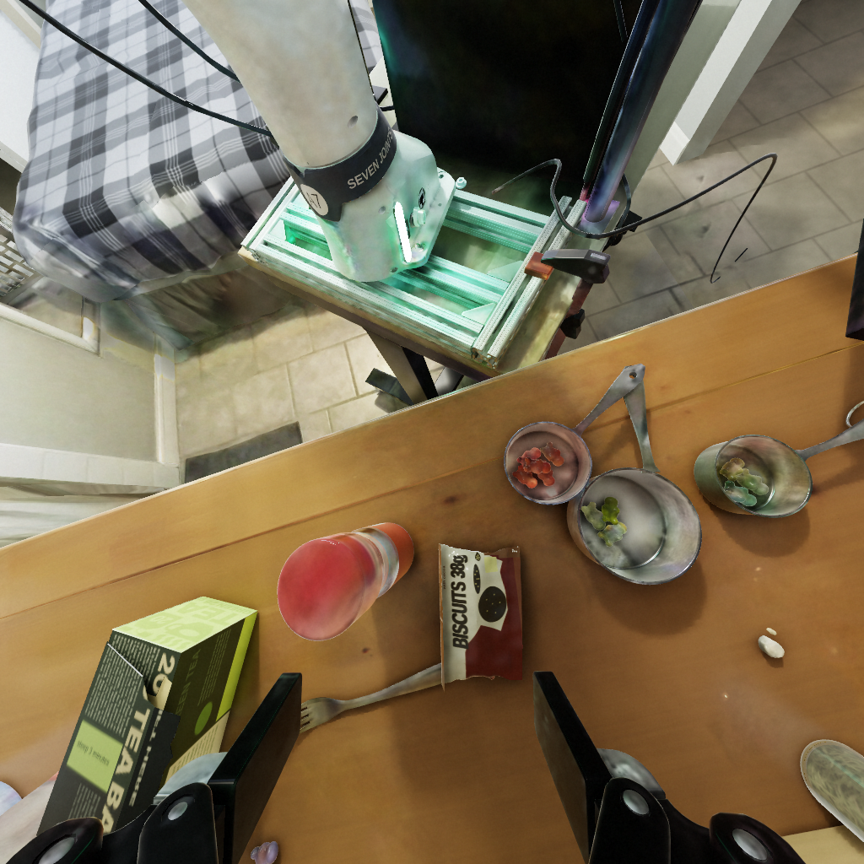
**Question:** What is the distance that the fingertips are from the metal fork @ (430, 677), in mm?
**Answer:** 172 mm.

**Question:** Break down the path from the hand to the red container @ (395, 542) into its three gripper-frame parts. Report lengths in mm.
**Answer:** Left by 24 mm / up by 20 mm / forward by 113 mm.

**Question:** remaining gripper advance to the small measuring cup @ (792, 497), in mm?
**Answer:** 101 mm.

**Question:** Is the small measuring cup @ (792, 497) leftwards compared to the claw?
**Answer:** No.

**Question:** The gripper tips — how far from the snack packet @ (496, 647), in mm?
**Answer:** 138 mm.

